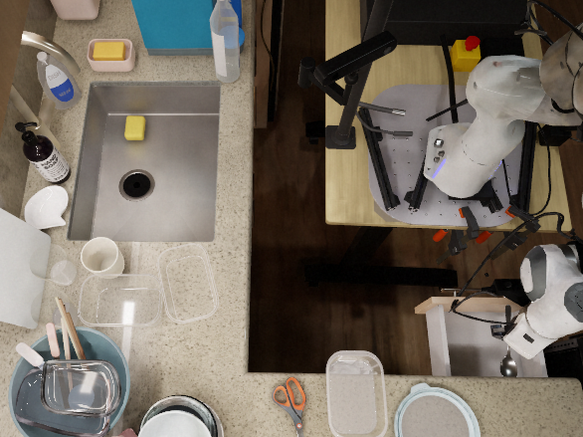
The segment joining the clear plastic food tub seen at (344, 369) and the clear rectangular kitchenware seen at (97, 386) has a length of twenty-two inches.
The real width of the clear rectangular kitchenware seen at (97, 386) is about seven inches.
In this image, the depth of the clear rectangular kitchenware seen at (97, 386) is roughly thirty-seven inches.
